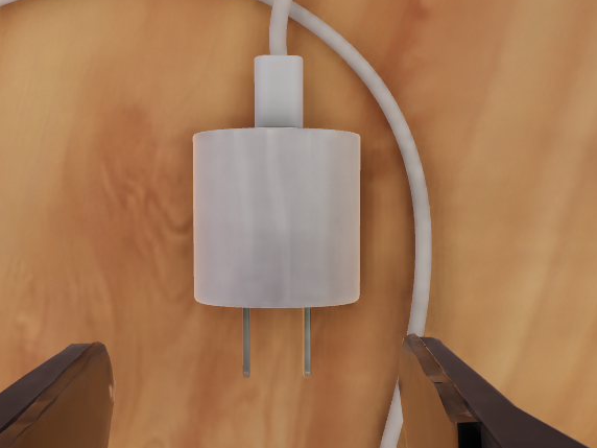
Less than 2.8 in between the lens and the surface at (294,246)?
Nope
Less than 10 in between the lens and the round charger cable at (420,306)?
Yep
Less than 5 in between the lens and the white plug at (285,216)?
Nope
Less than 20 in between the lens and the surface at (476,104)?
Yep
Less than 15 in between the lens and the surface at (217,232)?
Yep
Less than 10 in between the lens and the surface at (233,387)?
Yep
